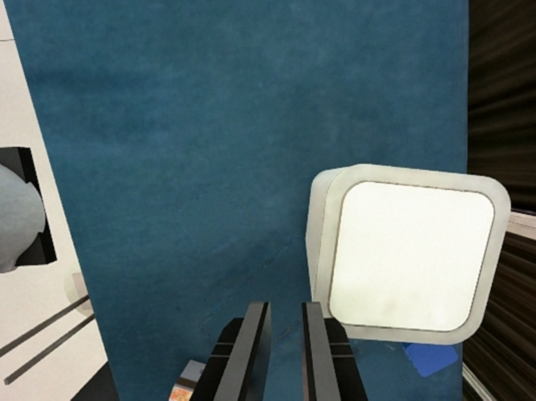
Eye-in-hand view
the white bin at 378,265 left or right of hand: Right.
the spot at 385,136 side relative to gripper (left/right): Right.
Up or down in image to aim the gripper at the spot at 385,136: Up.
the spot at 310,34 separation from fingertips: 0.35 metres.
the white bin ahead of fingertips along the gripper's axis: 0.09 metres.
